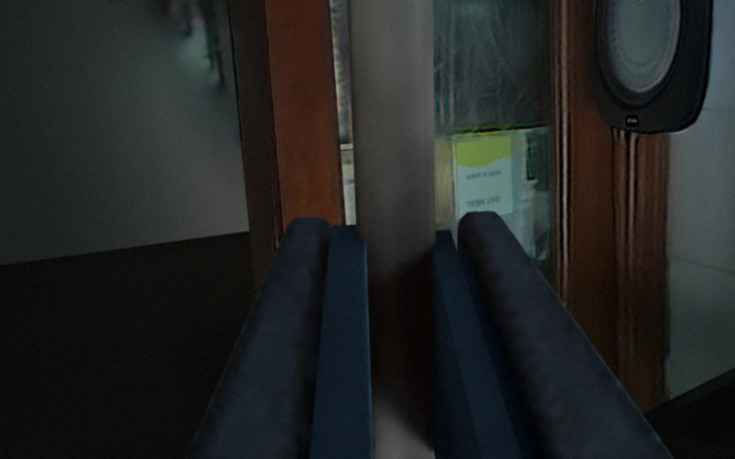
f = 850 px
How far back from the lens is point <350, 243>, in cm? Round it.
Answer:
approx. 7 cm
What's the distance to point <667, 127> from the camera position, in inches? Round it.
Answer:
approx. 44 in
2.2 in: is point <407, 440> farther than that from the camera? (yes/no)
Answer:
yes
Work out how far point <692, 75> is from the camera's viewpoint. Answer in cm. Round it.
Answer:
approx. 107 cm
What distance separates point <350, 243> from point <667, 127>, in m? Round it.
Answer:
approx. 1.13 m
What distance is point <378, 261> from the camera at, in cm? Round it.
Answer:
approx. 7 cm
